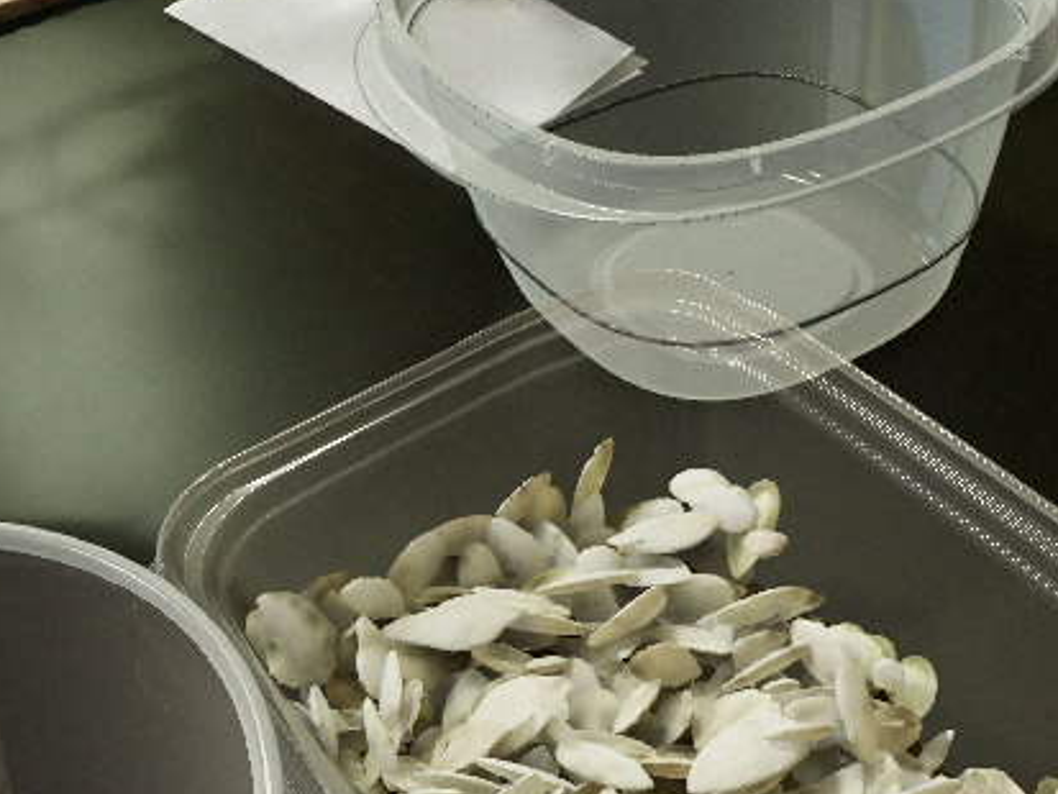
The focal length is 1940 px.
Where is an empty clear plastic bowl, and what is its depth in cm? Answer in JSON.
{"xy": [644, 55], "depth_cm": 56.7}
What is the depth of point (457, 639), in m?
0.37
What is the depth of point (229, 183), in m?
0.59
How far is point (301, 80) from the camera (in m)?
0.64
